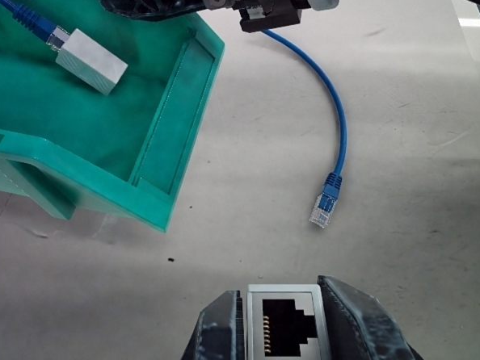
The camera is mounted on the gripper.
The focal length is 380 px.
**Question:** Before grasping the blue cable located at (56, 37), does the gripper need to go left?
**Answer:** yes

**Question:** Could you tell me how far to the left or right the light grey coupler located at (96, 64) is from the fingers? (Unit: m) Roughly is fine.
**Answer:** left 0.09 m

**Question:** How far does the arm still need to advance before the fingertips are even with the light grey coupler located at (96, 64)? (Unit: m) Roughly is fine.
**Answer:** 0.15 m

**Question:** Which vertical adjustment, up or down in the camera picture, aims the jaws straight at the blue cable located at (56, 37)?
**Answer:** up

**Question:** What vertical offset, in the gripper frame, lies between the light grey coupler located at (96, 64) and the gripper's approach axis? (Unit: m) Roughly is fine.
**Answer:** up 0.05 m

